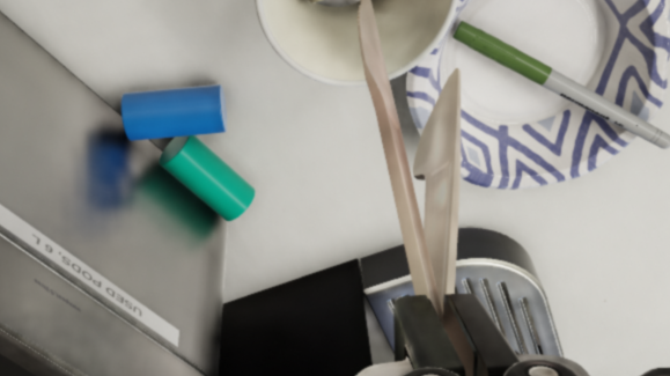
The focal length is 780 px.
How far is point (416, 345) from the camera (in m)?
0.145
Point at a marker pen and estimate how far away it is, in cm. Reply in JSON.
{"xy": [613, 113], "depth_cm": 46.3}
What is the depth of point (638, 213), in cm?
56.5
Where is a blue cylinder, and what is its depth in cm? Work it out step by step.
Position in the image: (166, 116)
Endpoints: (121, 117), (226, 107)
Apparent size = √((226 - 121)² + (117 - 107)²) = 105 px
Physical size ≈ 6.4 cm
Depth = focal length · physical size / apparent size = 780 · 6.4 / 105 = 47.5 cm
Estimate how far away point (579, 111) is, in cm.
49.7
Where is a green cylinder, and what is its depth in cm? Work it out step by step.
Position in the image: (189, 155)
Endpoints: (168, 142), (247, 209)
Apparent size = √((247 - 168)² + (209 - 142)²) = 104 px
Physical size ≈ 6.6 cm
Depth = focal length · physical size / apparent size = 780 · 6.6 / 104 = 49.5 cm
